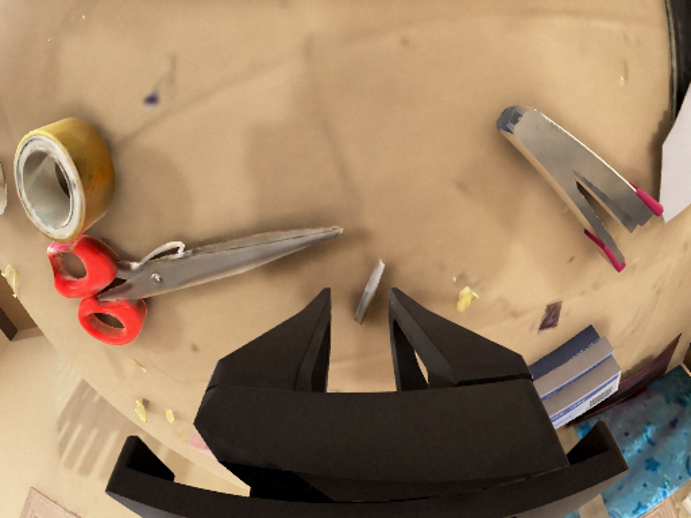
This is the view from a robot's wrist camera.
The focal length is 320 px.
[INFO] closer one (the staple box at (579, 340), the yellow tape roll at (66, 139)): the yellow tape roll
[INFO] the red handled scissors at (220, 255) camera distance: 0.122 m
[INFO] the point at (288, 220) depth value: 0.123 m
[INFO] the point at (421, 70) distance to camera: 0.092 m
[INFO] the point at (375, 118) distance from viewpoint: 0.101 m
